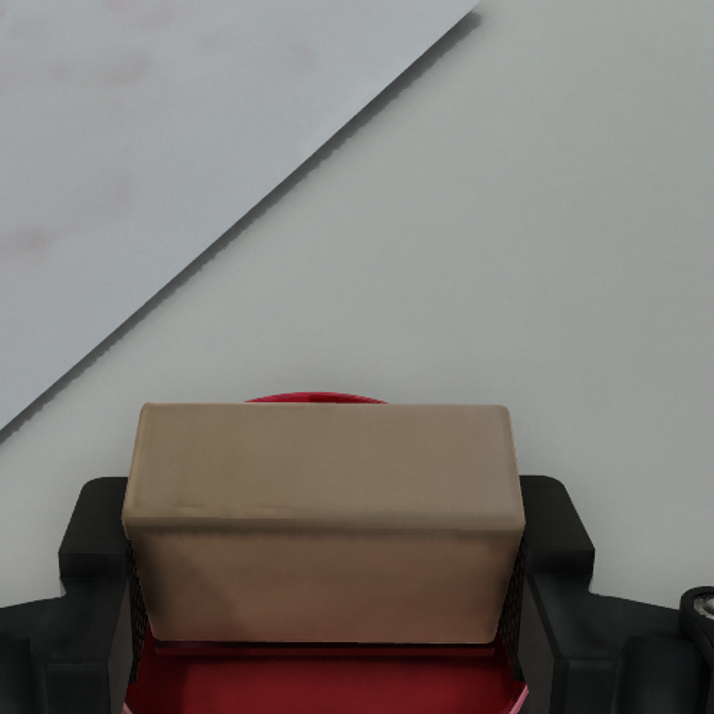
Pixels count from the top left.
**Is the camera more than 32 cm away from the tan rectangular block at (374,579)?**
Nope

**If you measured from the camera, would the spot at (198,165) or the spot at (338,592) be closer?**
The spot at (338,592)

**How far is the spot at (414,117) located from the tan rectangular block at (374,579)?**
12.9 cm

**what depth is the spot at (56,23) at**
24.9 cm

**Guess how far the spot at (596,115) is from the lens.**
24.0 cm

**How far off is the spot at (56,23) from the spot at (239,165)?**
6.5 cm

**distance the spot at (250,186) and the spot at (338,592)**
10.3 cm

